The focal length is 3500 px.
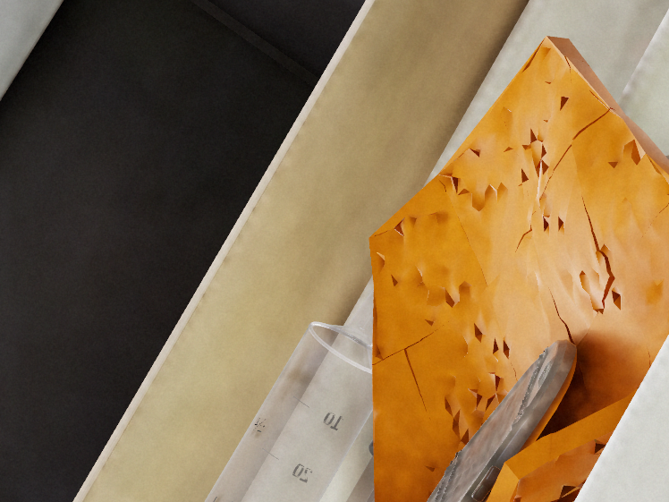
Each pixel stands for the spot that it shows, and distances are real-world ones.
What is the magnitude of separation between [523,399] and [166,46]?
1.579ft

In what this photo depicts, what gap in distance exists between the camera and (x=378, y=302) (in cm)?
98.1

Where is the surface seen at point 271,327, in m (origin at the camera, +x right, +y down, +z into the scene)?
(-0.018, 0.023, 1.024)

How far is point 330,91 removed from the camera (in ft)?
3.406

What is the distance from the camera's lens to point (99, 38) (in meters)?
1.353

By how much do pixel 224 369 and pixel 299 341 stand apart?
0.025 meters

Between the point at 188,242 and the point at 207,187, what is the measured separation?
0.076ft

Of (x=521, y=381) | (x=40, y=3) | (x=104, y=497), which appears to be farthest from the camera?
(x=40, y=3)

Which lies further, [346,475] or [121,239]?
[121,239]

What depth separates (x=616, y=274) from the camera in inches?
34.30

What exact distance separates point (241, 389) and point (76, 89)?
352 millimetres

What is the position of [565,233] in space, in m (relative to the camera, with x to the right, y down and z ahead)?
(0.059, -0.004, 0.895)

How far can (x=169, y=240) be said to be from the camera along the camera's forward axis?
1.354 m

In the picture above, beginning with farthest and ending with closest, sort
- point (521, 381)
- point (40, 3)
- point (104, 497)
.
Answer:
point (40, 3) > point (104, 497) > point (521, 381)

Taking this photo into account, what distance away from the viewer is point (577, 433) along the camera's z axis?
0.834m

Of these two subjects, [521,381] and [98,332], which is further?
[98,332]

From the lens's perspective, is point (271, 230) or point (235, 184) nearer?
point (271, 230)

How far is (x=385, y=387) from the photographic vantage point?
3.200ft

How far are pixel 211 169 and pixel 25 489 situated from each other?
0.146 metres

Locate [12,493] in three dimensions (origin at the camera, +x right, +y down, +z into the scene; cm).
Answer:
(-12.2, 9.2, 132.2)

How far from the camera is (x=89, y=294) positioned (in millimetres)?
1341

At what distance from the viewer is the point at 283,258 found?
1.027m

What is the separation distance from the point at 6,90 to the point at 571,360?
49.7cm
